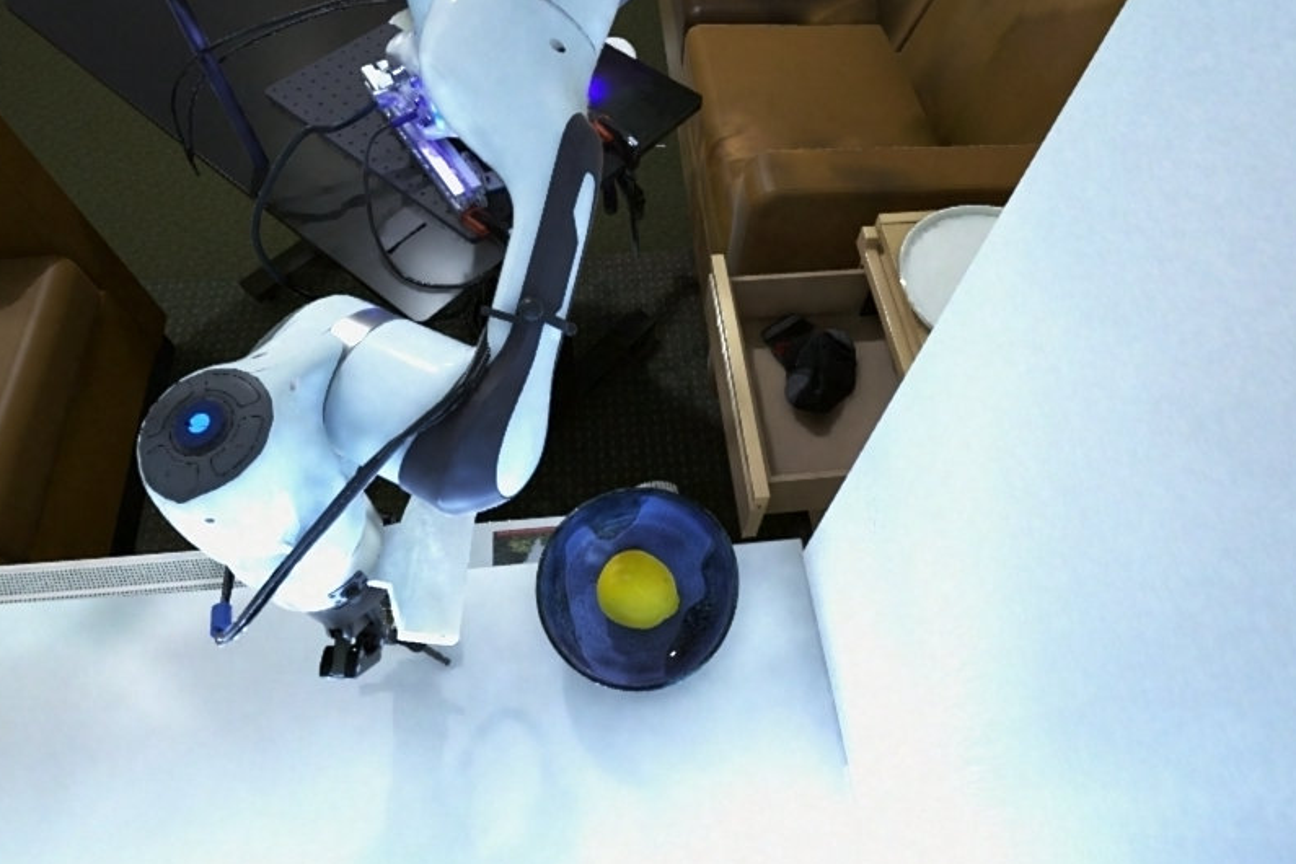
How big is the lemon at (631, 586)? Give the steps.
True span ≈ 7.1 cm
Edges: (608, 563), (664, 619)
Span in pixels = √((664 − 608)² + (619 − 563)²) = 79 px
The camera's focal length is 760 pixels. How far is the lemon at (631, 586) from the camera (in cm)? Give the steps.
Depth = focal length × true span ÷ span in pixels = 760 × 7.1 ÷ 79 = 68.3 cm
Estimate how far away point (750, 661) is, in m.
0.72
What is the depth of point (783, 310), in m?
1.21
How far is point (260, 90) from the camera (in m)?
1.17
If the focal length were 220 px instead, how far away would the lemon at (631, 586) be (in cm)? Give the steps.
Depth = focal length × true span ÷ span in pixels = 220 × 7.1 ÷ 79 = 19.8 cm
